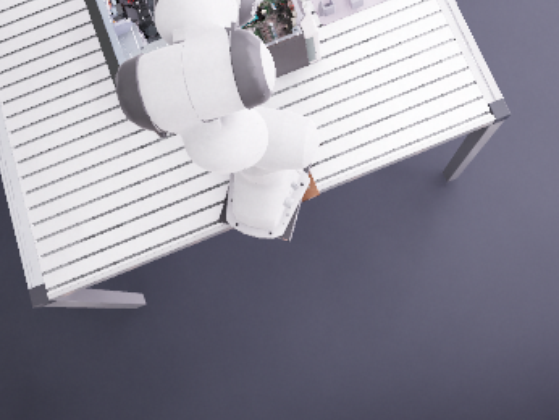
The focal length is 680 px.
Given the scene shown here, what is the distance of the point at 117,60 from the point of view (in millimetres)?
1504

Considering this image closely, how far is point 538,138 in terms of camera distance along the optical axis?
2.337 m

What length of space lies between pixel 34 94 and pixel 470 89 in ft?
3.527

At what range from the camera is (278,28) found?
163.5 cm

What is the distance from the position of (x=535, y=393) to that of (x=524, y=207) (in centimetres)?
61.2

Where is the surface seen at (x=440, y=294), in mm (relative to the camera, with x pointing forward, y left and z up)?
(2293, -546, -286)

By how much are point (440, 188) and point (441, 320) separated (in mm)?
452

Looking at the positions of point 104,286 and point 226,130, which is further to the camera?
point 104,286

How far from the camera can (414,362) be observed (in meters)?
2.270

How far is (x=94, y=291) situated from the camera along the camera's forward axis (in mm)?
1934

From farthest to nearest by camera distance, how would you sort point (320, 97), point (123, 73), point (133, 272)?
point (133, 272), point (320, 97), point (123, 73)

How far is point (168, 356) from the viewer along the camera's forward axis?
7.723 ft

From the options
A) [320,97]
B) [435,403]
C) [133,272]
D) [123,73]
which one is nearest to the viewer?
[123,73]

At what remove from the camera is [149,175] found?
5.364ft

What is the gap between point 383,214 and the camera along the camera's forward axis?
2.352m

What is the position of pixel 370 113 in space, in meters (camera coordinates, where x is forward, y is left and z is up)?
(1.604, -0.220, 0.231)

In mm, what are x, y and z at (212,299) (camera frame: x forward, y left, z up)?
(2368, 229, -307)

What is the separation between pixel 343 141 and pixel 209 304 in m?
0.989

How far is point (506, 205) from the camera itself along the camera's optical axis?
2314 mm

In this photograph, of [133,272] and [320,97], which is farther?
[133,272]

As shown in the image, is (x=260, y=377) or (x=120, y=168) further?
(x=260, y=377)

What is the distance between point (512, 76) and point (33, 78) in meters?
1.616

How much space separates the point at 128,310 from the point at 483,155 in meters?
1.354
